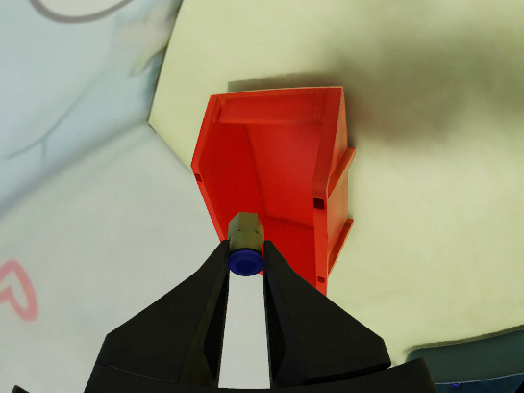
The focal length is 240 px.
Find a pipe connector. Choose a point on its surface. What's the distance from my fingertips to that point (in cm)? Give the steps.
Where the fingertips would meet: at (246, 249), depth ≈ 11.2 cm
Pipe connector: at (251, 257), depth ≈ 9.5 cm
Forward = object depth - fingertip depth = 9.5 - 11.2 = -1.7 cm
Right of the fingertips ≈ 0.2 cm
Down from the fingertips ≈ -0.2 cm
Total distance = √(forward² + right² + down²) = √((-1.7)² + 0.2² + (-0.2)²) = 1.7 cm
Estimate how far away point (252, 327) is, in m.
0.25
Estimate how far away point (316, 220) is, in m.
0.14
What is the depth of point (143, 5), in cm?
17.9
